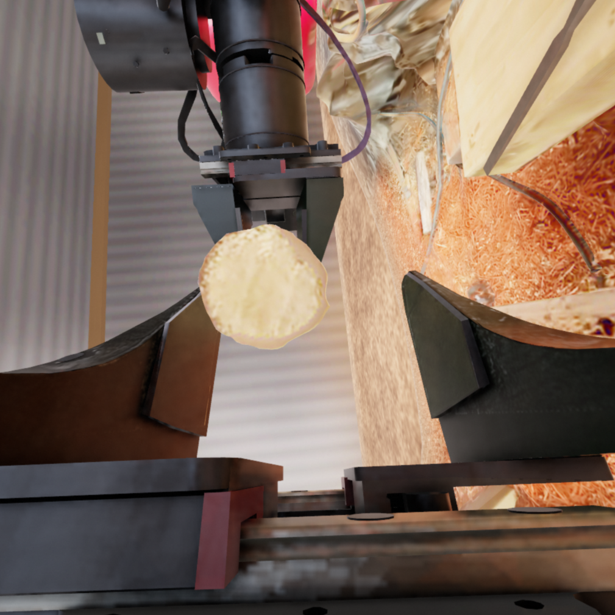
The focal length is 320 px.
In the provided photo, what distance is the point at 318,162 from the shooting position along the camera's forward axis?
181mm

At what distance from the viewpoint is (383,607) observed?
0.100 feet

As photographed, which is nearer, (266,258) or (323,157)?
(266,258)

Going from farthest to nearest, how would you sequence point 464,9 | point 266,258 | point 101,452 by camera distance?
point 464,9 → point 266,258 → point 101,452

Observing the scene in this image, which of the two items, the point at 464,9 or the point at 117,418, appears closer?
the point at 117,418

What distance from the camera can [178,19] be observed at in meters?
0.180

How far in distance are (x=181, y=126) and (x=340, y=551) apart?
0.283 m

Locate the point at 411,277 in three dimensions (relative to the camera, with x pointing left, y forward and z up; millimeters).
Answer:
(-45, 137, 13)

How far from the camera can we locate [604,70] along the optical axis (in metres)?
0.191

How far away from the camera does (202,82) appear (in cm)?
21.5

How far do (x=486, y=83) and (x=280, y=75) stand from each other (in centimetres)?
20.7

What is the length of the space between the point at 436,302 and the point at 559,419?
5.4 centimetres

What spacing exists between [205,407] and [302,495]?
0.166 feet

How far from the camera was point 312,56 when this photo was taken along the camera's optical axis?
61.7 cm

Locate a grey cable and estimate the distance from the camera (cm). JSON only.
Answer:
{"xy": [439, 129], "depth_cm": 72.4}

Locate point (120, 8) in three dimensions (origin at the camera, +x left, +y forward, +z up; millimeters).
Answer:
(104, 177, 166)

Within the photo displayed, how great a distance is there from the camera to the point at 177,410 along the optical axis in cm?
10.4

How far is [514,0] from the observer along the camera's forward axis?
0.241m
